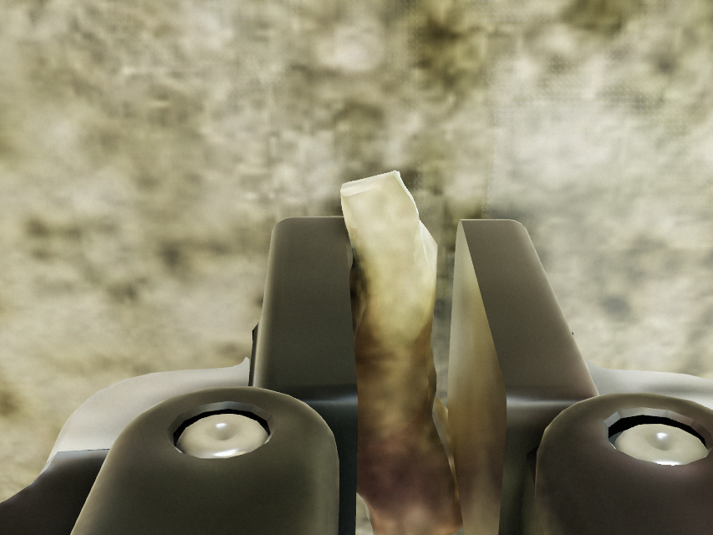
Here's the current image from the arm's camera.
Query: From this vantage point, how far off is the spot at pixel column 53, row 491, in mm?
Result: Around 55 mm.
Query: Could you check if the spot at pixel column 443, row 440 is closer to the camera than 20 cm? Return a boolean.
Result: True
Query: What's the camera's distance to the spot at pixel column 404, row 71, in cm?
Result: About 9.5 cm from the camera.
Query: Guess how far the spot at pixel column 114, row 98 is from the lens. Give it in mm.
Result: The depth is 96 mm.
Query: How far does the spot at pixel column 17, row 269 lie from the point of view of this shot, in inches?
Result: I'd estimate 4.2 in.
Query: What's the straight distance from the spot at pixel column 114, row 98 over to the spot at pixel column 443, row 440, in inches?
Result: I'd say 1.9 in.
